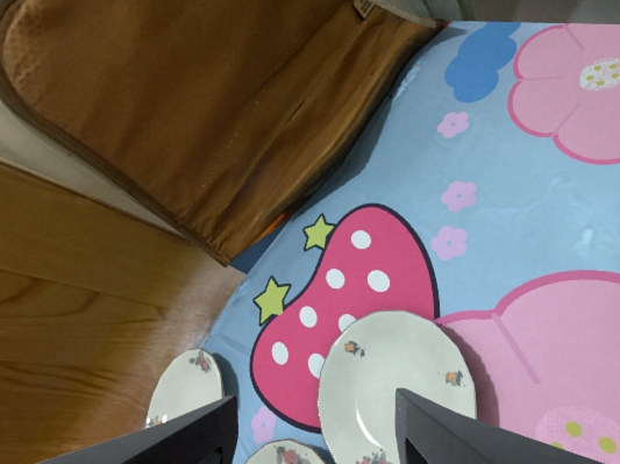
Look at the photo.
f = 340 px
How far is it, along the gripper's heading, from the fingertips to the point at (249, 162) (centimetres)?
Ignoring sideways offset, the point at (249, 162) is ahead of the fingertips along the tool axis by 30.2 centimetres.
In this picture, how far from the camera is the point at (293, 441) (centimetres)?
The camera sees the point at (293, 441) at a depth of 25.3 centimetres.
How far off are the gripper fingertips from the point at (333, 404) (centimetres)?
Straight-line range from the fingertips to the point at (333, 404): 16.7 centimetres.
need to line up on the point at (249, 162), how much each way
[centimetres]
In the plane normal to the approach direction, the tool must move to align with the point at (249, 162) by 9.3 centimetres to the left and 10.6 centimetres up.
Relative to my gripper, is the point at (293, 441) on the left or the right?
The side of the gripper that the point at (293, 441) is on is the left.
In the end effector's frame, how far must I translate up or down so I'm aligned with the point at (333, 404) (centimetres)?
For the arm to point straight at the point at (333, 404), its up/down shift in the end effector's frame is 8.7 centimetres down.
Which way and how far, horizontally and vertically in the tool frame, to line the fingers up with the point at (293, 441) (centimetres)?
The alignment correction needed for the point at (293, 441) in the gripper's own frame is 2.5 centimetres to the left and 11.3 centimetres down.
